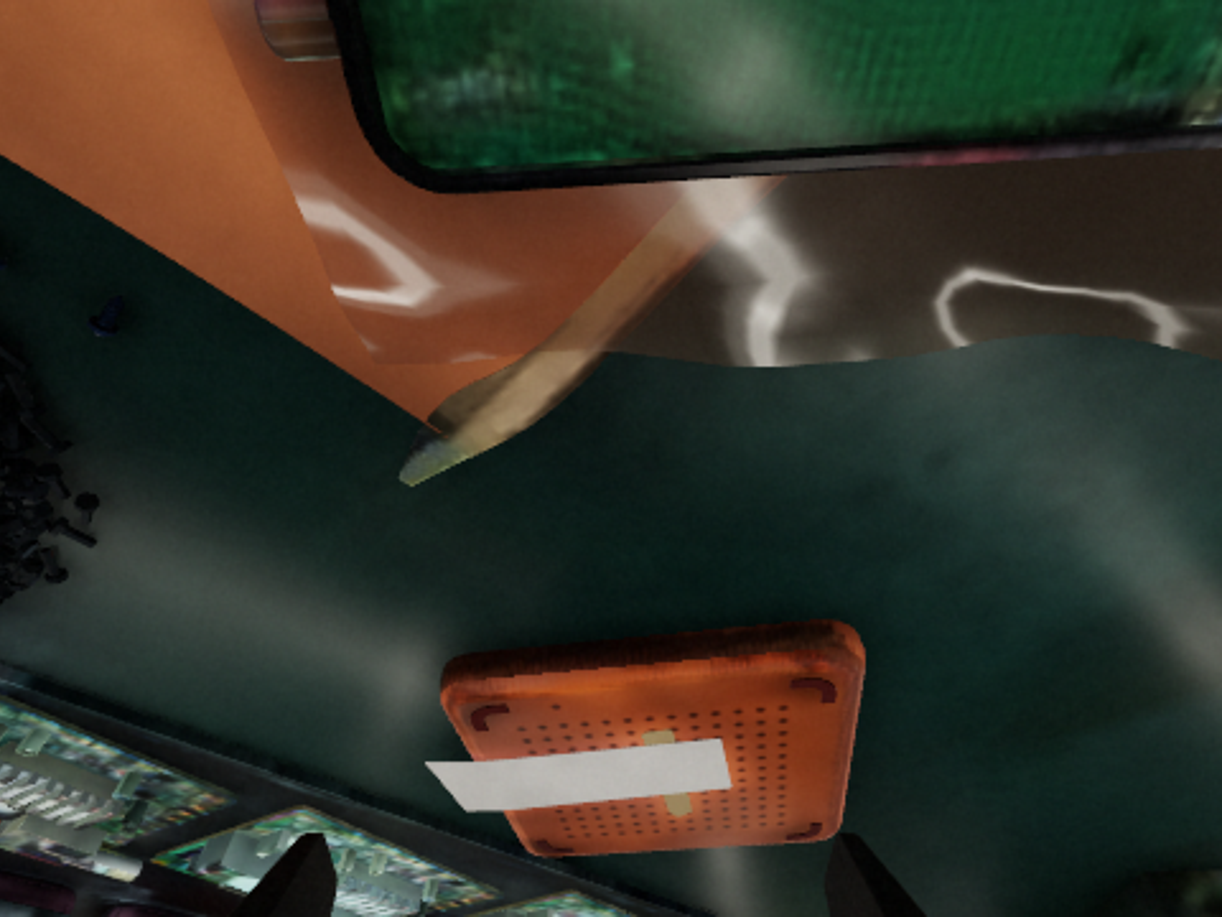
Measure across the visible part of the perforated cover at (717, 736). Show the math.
Real size ≈ 12.2 cm
Endpoints: (468, 751), (855, 728)
Apparent size = √((855 - 468)² + (751 - 728)²) = 388 px
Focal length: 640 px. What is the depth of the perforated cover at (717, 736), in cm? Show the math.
Depth = focal length · real size / apparent size = 640 · 12.2 / 388 = 20.1 cm
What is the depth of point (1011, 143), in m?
0.080
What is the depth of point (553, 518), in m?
0.160
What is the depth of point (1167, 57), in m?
0.077
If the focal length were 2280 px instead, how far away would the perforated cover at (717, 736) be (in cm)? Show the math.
Depth = focal length · real size / apparent size = 2280 · 12.2 / 388 = 71.7 cm
